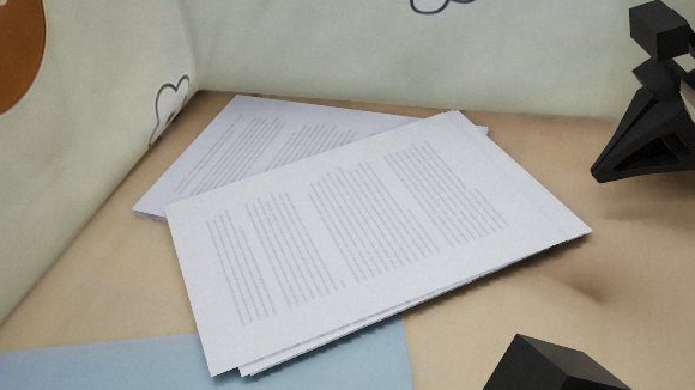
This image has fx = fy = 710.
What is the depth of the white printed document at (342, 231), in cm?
62.9
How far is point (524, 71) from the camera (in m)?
0.699
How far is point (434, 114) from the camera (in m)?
0.756
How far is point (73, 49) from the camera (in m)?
0.636
